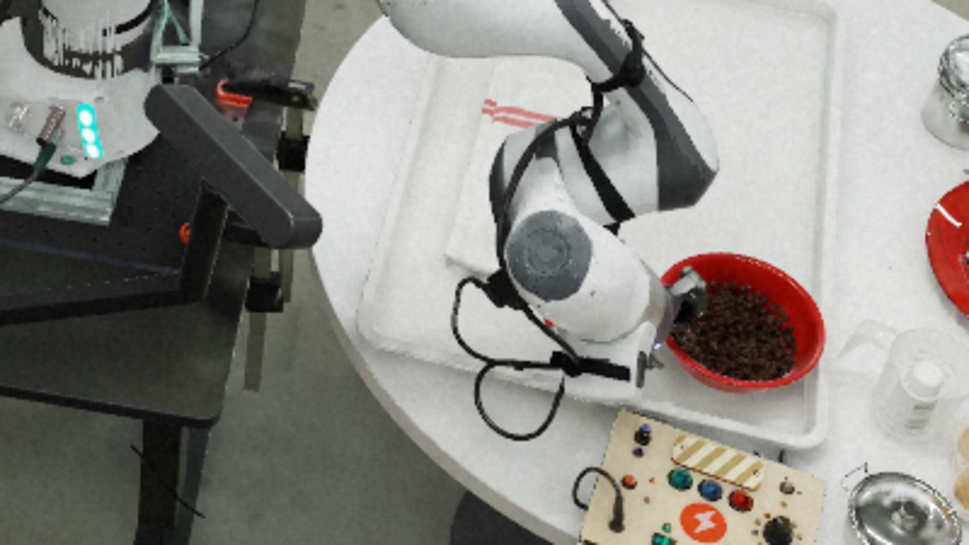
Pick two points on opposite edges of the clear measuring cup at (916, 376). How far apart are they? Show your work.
Actual span ~ 11.2 cm
Endpoints: (872, 319), (949, 420)
Span in pixels = sqrt((949 - 872)**2 + (420 - 319)**2) = 127 px
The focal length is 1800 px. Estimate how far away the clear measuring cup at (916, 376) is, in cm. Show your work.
Distance = focal length * actual span / span in pixels = 1800 * 11.2 / 127 = 158.7 cm
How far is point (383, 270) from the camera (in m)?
1.78
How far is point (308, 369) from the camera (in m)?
2.62
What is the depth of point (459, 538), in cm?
243.5
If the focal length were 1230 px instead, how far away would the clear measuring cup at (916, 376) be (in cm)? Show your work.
Distance = focal length * actual span / span in pixels = 1230 * 11.2 / 127 = 108.5 cm
